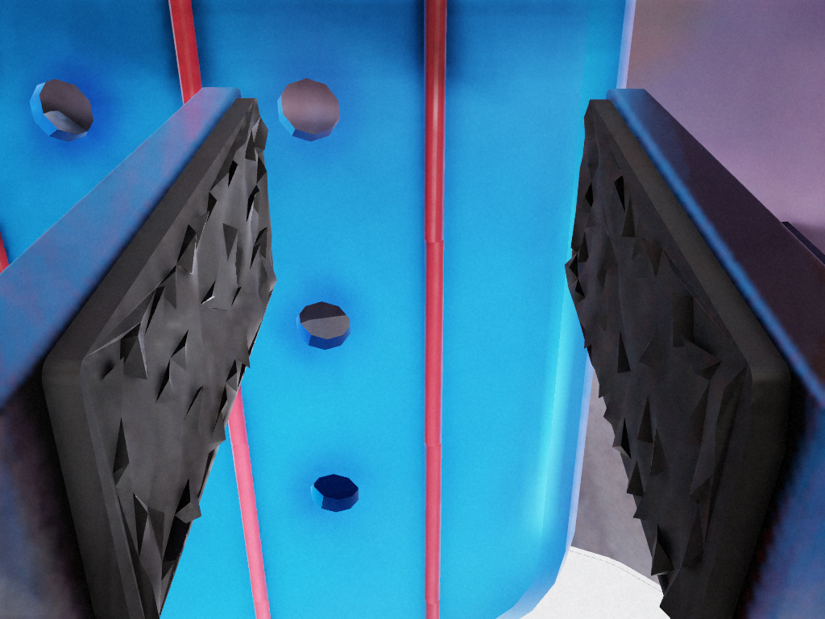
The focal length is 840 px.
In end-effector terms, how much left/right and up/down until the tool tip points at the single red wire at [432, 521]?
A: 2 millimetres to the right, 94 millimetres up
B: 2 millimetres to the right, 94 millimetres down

B

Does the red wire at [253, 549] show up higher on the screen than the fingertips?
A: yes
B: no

B

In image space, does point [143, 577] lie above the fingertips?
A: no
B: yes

A

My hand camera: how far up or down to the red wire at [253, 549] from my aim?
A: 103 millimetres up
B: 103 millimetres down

B

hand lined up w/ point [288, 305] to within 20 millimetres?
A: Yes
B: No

B

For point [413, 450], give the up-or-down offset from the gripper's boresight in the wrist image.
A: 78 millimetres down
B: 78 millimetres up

A

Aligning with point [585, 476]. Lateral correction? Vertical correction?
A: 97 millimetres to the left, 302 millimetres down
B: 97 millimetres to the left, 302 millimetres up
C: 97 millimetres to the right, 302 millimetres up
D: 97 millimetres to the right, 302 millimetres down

D

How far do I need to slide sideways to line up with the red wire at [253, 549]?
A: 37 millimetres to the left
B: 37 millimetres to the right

A

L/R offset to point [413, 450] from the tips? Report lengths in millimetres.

2 millimetres to the left.

